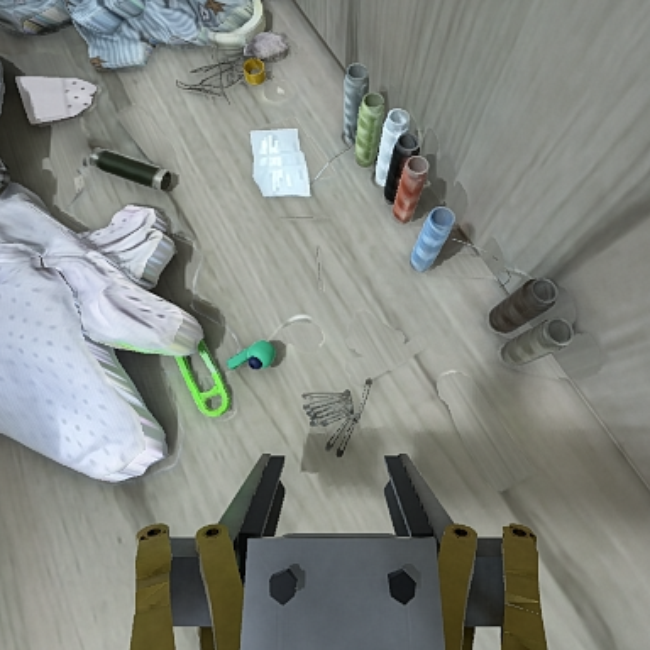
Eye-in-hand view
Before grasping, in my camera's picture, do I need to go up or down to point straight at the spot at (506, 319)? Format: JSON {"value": "up"}
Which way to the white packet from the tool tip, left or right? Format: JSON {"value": "left"}
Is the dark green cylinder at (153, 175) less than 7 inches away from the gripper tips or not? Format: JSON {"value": false}
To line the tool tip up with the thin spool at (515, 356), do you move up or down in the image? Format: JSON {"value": "up"}
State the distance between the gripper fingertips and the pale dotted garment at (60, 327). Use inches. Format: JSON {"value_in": 6.7}
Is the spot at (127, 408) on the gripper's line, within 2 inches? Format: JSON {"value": false}
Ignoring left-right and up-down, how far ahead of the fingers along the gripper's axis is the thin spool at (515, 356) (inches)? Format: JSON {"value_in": 1.4}
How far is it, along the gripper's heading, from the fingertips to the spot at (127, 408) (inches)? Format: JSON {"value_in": 0.7}
